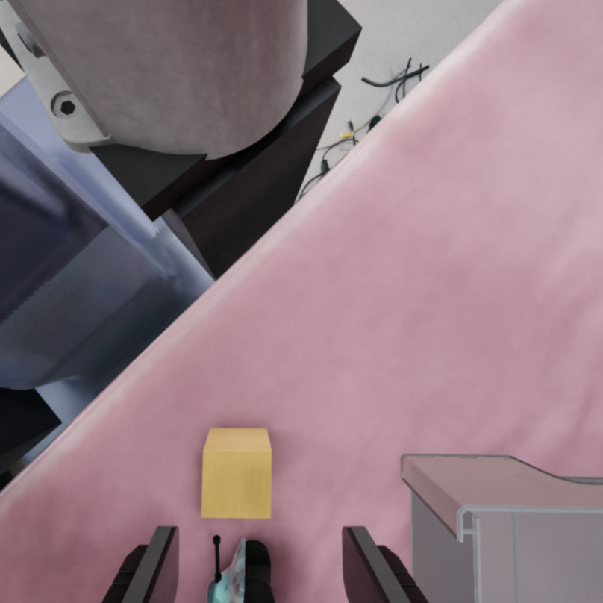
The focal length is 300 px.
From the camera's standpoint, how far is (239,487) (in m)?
0.142

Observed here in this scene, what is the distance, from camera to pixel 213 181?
18.8 cm

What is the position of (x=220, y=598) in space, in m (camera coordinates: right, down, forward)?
(-0.045, 0.151, 0.142)

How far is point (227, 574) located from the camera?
151mm

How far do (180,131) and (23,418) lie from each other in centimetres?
50.4

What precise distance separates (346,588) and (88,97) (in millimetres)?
223

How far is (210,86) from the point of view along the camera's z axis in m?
0.133

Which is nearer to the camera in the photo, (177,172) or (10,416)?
(177,172)

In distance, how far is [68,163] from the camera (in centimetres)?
48.4

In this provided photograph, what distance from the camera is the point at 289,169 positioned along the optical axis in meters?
0.270

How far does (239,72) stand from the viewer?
13.5 cm

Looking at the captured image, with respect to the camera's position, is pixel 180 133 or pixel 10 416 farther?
pixel 10 416

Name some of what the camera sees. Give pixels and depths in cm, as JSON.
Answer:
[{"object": "yellow block", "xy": [230, 467], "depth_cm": 14.2}]

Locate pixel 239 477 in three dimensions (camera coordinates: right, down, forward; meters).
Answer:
(-0.034, 0.088, 0.143)

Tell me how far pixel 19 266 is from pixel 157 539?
0.331m

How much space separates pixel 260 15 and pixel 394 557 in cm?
20.0

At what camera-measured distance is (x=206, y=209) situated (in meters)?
0.201
